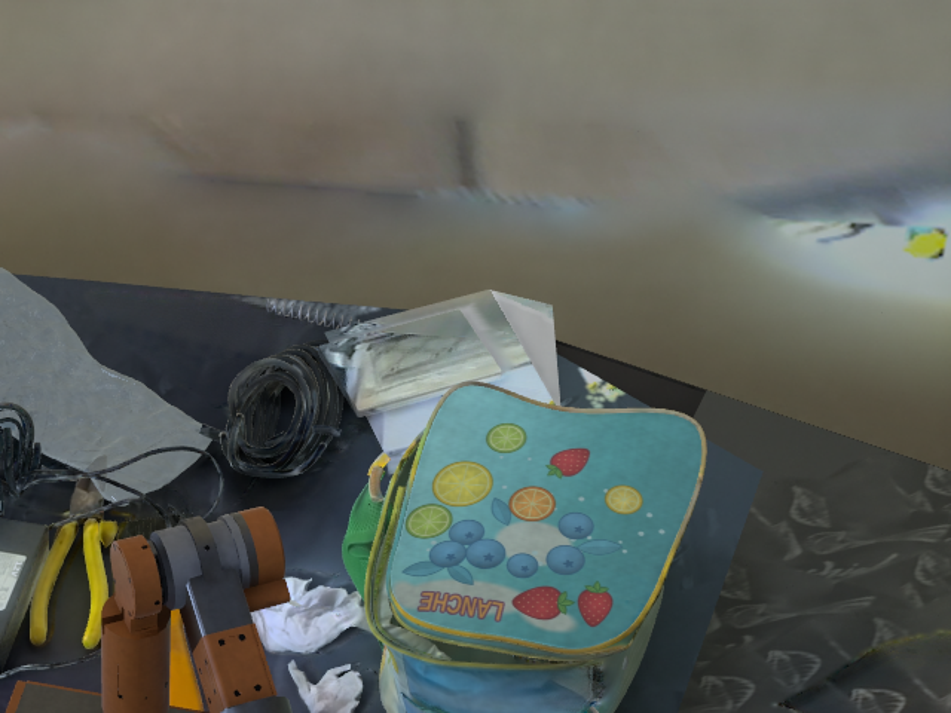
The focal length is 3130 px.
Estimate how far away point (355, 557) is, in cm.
227.0
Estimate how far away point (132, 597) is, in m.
1.770
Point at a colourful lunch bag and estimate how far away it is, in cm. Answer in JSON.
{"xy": [520, 516], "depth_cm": 221.5}
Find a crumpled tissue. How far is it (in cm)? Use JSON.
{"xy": [327, 697], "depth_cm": 224.6}
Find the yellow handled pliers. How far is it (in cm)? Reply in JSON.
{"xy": [69, 532], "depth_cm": 233.8}
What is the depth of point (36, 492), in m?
2.398
